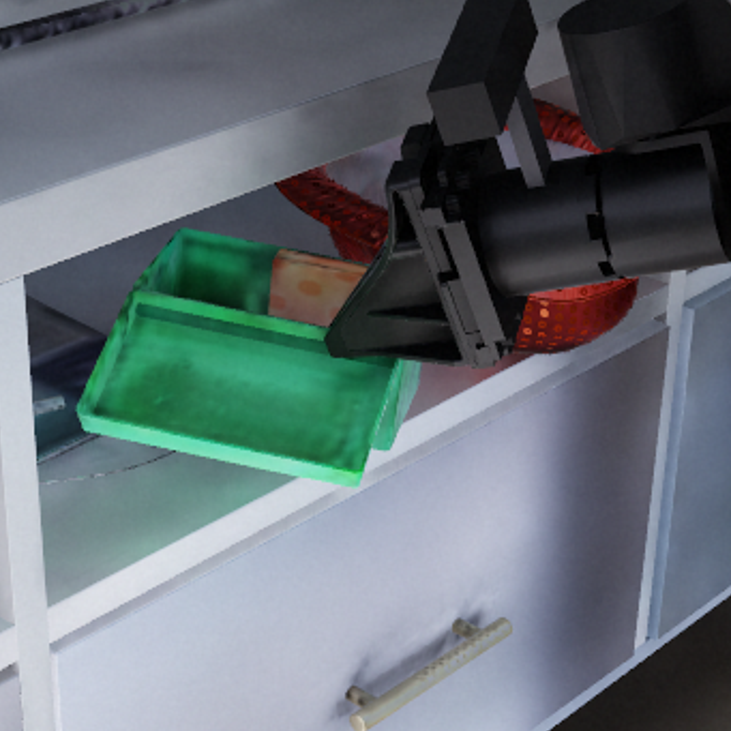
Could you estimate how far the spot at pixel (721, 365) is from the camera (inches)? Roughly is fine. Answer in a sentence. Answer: Along the camera's viewing axis, the spot at pixel (721, 365) is 51 inches out.
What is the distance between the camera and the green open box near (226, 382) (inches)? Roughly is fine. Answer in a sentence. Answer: From where the picture was taken, the green open box near (226, 382) is about 36 inches away.
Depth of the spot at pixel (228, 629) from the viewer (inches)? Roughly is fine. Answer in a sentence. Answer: The spot at pixel (228, 629) is at a depth of 39 inches.
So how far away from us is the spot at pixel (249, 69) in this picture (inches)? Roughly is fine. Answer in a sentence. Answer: From the lens, the spot at pixel (249, 69) is about 37 inches away.
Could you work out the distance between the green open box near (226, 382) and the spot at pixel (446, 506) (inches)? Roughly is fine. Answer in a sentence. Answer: The actual distance between the green open box near (226, 382) and the spot at pixel (446, 506) is close to 9 inches.
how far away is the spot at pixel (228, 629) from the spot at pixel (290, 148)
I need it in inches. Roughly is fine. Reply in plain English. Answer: Straight-line distance, the spot at pixel (290, 148) to the spot at pixel (228, 629): 10 inches.
